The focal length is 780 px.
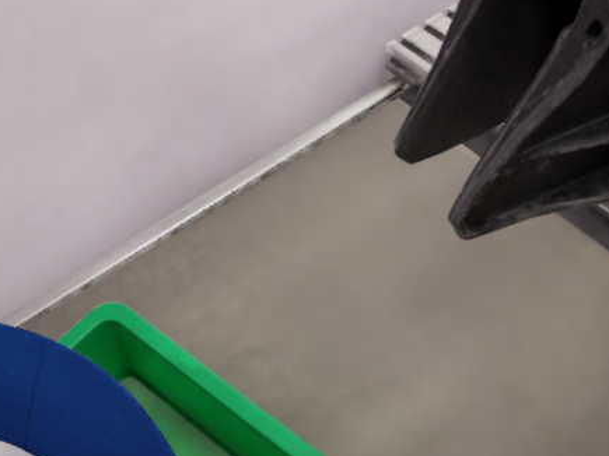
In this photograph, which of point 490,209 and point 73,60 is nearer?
point 490,209

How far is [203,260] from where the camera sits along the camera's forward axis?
578 millimetres

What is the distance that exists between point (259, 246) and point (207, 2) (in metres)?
0.18

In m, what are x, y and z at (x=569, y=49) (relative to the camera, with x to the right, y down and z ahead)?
(0.081, -0.055, 0.240)

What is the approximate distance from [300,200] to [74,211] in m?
0.17

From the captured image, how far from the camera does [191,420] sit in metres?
0.50

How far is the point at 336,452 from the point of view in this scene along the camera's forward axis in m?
0.48

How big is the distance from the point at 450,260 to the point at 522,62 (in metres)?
0.28

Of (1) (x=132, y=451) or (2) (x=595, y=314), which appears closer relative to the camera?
(1) (x=132, y=451)

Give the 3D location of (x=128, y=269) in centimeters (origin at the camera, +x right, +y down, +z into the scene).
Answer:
(-13.1, 3.1, 57.7)

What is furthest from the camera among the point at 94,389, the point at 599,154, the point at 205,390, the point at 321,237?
the point at 321,237

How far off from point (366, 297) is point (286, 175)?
13.1 cm

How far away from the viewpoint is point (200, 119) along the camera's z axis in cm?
62.0

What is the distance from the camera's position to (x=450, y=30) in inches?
11.86

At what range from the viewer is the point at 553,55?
246mm

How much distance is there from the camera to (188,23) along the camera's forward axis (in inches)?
21.64

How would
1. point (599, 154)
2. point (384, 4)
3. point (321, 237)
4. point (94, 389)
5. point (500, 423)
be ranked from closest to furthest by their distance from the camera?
point (599, 154)
point (94, 389)
point (500, 423)
point (321, 237)
point (384, 4)

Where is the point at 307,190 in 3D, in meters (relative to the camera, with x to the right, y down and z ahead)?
(0.002, -0.029, 0.616)

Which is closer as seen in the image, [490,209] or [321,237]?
[490,209]

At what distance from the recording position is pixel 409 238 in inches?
22.93

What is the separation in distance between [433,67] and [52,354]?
186 mm

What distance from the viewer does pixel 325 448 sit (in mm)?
486

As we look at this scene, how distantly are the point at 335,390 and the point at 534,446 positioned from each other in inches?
5.00
